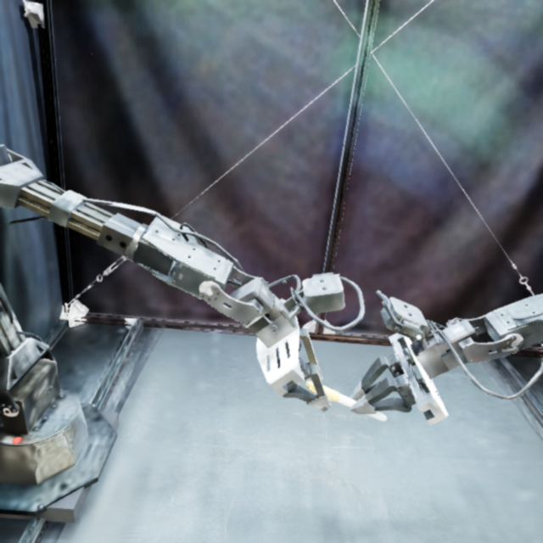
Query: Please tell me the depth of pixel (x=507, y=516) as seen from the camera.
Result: Along the camera's viewing axis, pixel (x=507, y=516) is 693 mm out.
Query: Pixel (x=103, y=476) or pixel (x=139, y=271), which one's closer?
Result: Looking at pixel (x=139, y=271) and pixel (x=103, y=476), the camera sits closer to pixel (x=103, y=476).
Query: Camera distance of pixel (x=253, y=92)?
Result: The depth of pixel (x=253, y=92) is 878 mm.
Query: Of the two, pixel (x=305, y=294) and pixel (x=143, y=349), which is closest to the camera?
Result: Looking at pixel (x=305, y=294) and pixel (x=143, y=349), the camera sits closer to pixel (x=305, y=294).
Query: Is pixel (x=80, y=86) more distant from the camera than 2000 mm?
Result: No
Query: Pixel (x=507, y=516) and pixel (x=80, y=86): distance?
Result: Measured point to point, pixel (x=507, y=516) and pixel (x=80, y=86) are 1066 mm apart.
